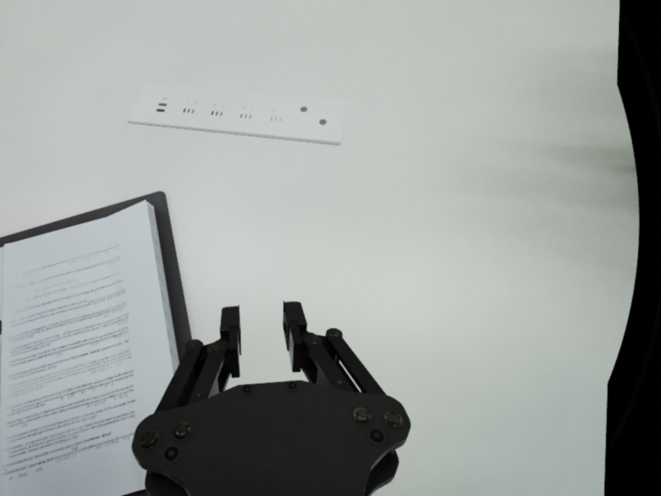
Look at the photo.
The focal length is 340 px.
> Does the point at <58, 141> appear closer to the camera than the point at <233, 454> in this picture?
No
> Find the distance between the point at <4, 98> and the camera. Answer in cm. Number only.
45.2
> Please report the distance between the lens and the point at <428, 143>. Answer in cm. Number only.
46.3
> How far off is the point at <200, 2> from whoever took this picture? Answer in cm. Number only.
54.5
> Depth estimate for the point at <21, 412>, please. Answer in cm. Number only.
29.5
